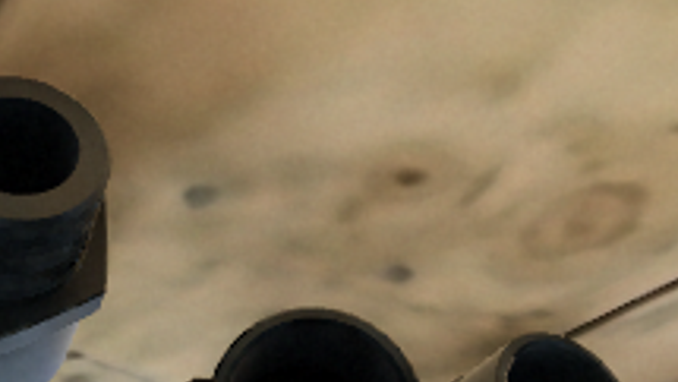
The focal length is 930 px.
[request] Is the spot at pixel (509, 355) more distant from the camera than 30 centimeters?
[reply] No.
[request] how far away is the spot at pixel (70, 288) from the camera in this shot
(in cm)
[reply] Around 10.9 centimeters.
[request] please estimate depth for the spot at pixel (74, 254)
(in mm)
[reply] It's roughly 103 millimeters from the lens.
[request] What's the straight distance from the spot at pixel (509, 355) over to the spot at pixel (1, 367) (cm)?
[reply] My estimate is 7.4 centimeters.
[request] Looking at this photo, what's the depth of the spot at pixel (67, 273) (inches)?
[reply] About 4.2 inches.
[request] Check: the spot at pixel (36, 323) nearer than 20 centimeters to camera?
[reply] Yes.
